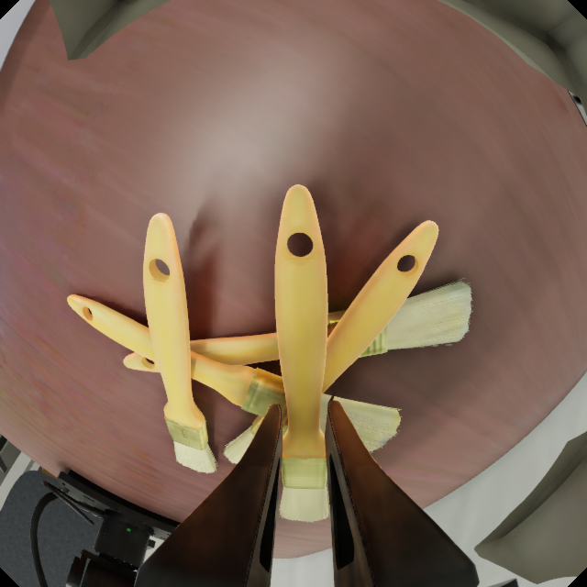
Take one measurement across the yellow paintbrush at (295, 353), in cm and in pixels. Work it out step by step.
Real size ≈ 1.5 cm
Edge pixels: (278, 353), (326, 353)
Size in the image = 326 − 278 = 48 px
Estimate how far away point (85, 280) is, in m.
0.107
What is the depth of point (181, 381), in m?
0.102
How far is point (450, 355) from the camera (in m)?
0.129
